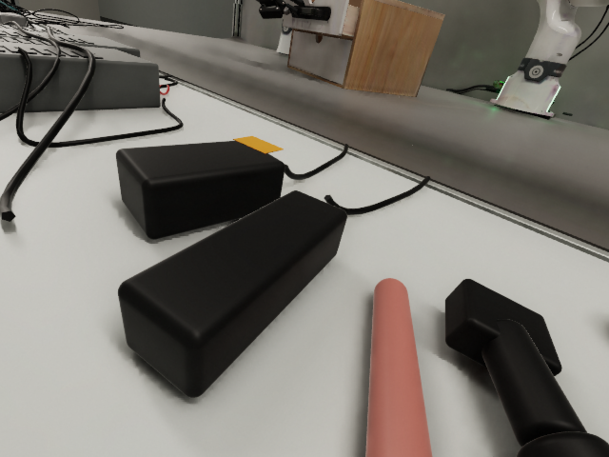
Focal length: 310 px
what depth is the pink rod at (394, 356) at
Report lengths in centimetres.
Answer:
10.6
Which is the more faraway one, the spot at (52, 49) or the adapter at (201, 311)?
Answer:
spot at (52, 49)
Tell me how far into the scene the spot at (447, 22) sits, measured from the camera. Report lengths in centimetres.
Answer:
128.2
So how far away from us is the spot at (304, 334) in this picture (centimetres)?
Answer:
12.7
Which has the larger distance to the camera, the spot at (73, 138) or the spot at (496, 83)?
Answer:
spot at (496, 83)
I'd like the distance from the camera to the spot at (183, 359). Report lengths in centimetres.
Answer:
8.5
Compute the depth of the spot at (112, 291) in camera coordinates. Report lengths in centimetres.
Answer:
12.6
